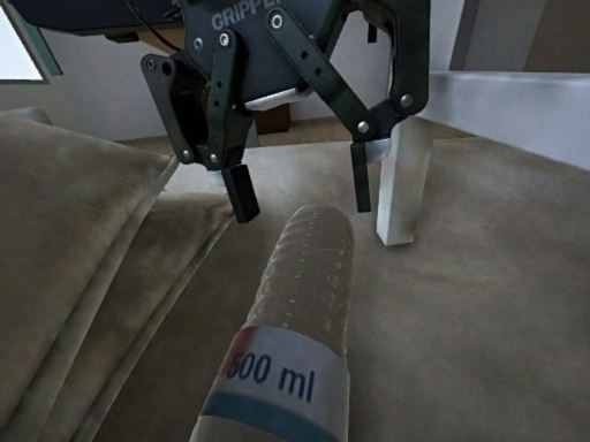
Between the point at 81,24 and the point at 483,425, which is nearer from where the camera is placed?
the point at 483,425

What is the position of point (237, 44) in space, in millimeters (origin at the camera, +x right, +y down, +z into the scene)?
(-26, -81, 104)

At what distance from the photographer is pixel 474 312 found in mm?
156

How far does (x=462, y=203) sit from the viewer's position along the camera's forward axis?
0.26m

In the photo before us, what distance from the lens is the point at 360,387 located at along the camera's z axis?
0.429 feet

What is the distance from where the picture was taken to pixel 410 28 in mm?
87

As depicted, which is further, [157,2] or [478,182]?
[157,2]

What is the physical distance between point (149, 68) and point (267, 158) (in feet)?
0.62

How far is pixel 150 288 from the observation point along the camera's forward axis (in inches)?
4.56

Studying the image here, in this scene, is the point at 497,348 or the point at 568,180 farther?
the point at 568,180

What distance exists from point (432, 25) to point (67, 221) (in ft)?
0.66

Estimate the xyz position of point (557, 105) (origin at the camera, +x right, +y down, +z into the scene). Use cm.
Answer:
(8.6, -3.8, 7.4)

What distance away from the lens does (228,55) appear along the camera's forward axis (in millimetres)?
107

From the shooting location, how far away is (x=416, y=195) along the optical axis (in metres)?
0.20

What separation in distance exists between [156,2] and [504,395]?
60.3 centimetres

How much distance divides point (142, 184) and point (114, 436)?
0.490ft

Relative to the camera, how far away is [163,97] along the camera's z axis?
12.9cm

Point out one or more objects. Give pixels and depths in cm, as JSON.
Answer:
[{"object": "water bottle", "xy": [284, 393], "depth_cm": 8.1}]
